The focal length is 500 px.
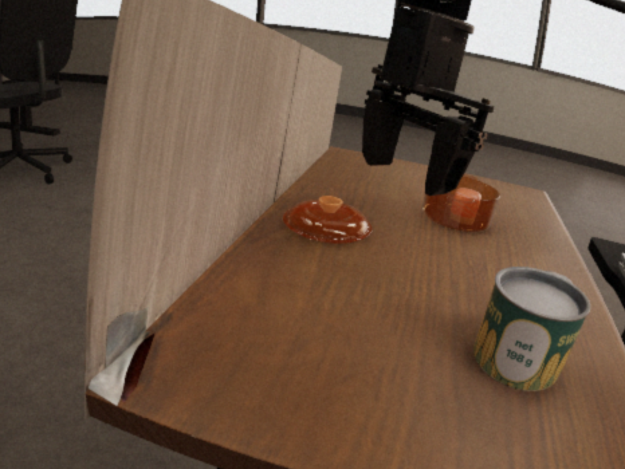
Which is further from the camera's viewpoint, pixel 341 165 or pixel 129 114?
pixel 341 165

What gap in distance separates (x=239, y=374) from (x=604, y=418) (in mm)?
233

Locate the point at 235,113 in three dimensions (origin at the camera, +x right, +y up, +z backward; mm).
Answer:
(-59, 93, -373)

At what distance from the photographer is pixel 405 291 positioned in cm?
39.1

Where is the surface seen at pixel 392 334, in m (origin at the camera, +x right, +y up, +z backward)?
(0.055, -0.068, -0.336)

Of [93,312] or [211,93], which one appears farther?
[211,93]

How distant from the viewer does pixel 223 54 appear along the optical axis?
32.7 cm

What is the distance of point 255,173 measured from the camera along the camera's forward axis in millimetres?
451

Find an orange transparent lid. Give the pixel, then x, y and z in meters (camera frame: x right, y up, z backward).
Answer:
(331,221), at (0.018, 0.012, -0.458)

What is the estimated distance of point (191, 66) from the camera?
0.942 feet

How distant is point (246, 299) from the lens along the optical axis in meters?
0.354

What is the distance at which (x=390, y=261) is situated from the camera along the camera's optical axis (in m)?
0.436

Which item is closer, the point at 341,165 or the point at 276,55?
the point at 276,55

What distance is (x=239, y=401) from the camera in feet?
0.852

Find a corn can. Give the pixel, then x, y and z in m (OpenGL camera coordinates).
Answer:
[499, 343], at (0.117, -0.067, -0.292)

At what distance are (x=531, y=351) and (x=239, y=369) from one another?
0.176 meters

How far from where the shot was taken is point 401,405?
0.892 feet

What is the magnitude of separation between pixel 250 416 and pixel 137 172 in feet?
0.472

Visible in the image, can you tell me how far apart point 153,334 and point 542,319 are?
0.779ft
